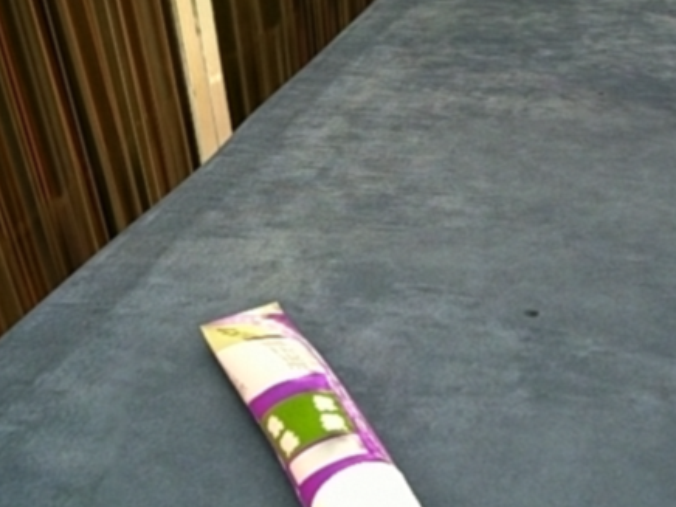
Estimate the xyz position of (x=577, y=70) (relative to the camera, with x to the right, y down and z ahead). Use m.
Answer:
(0.165, -0.126, 0.620)

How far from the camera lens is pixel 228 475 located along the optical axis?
31.4 cm

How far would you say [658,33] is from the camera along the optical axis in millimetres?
669

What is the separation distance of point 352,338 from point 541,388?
0.08m

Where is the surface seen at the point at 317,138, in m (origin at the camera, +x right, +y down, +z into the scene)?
(-0.013, -0.073, 0.560)

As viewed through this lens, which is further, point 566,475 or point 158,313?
point 158,313

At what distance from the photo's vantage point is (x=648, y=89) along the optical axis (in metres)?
0.58

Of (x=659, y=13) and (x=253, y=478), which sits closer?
(x=253, y=478)

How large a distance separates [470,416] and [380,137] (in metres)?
0.26

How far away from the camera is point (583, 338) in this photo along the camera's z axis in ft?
1.20

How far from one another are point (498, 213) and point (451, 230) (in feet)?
0.10

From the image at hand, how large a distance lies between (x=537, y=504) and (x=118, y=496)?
0.478 feet

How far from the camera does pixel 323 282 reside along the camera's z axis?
0.42m

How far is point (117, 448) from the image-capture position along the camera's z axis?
330 mm

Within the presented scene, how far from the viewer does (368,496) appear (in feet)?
0.85

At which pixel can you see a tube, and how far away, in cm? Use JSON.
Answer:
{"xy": [309, 396], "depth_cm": 30.2}

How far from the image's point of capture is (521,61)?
2.114 feet

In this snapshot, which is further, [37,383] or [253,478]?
[37,383]
